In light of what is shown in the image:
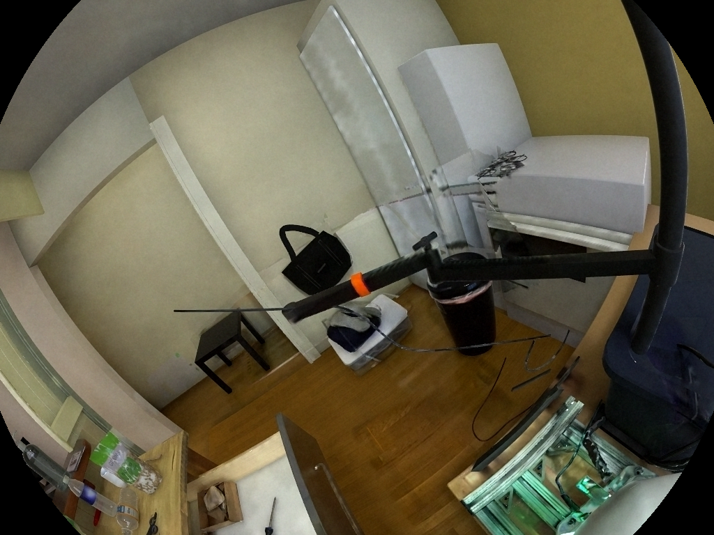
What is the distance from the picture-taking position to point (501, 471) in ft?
1.006

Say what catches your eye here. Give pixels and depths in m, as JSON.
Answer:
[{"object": "storage box", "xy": [360, 366], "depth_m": 1.687}, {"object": "small cardboard box", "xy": [213, 511], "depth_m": 0.464}]

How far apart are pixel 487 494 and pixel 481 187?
1.181m

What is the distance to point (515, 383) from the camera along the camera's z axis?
3.707 feet

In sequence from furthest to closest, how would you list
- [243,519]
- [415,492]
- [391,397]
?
[391,397] → [415,492] → [243,519]

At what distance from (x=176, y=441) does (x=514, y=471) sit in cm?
91.9

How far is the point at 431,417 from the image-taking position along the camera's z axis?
4.014ft

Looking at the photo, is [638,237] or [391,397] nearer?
[638,237]

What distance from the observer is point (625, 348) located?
23.0 cm

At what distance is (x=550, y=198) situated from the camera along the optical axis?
81.8cm

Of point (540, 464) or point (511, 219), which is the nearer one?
point (540, 464)

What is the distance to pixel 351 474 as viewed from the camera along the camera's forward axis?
1113 mm

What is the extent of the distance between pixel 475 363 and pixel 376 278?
1329mm

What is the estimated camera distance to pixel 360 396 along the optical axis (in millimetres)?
1565

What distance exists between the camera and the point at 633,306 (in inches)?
10.26

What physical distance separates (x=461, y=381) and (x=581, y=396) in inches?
41.62

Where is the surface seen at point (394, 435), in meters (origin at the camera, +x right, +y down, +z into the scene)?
(0.202, 0.908, 1.229)

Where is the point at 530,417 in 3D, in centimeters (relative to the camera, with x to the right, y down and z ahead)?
(30.0, 26.0, 33.8)
